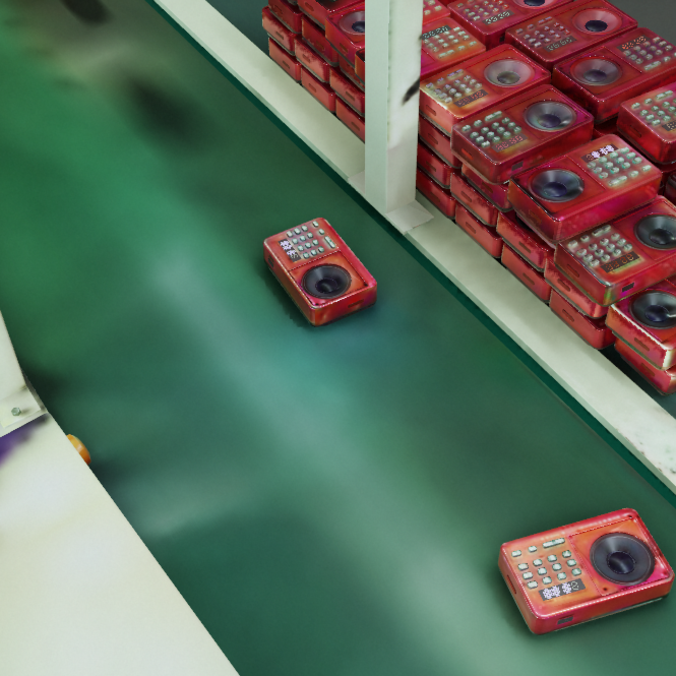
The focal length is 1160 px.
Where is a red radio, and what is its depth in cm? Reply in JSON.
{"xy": [612, 580], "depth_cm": 87.0}
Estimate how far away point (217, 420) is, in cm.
104.5
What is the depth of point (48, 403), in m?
1.079
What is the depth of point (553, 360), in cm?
104.0
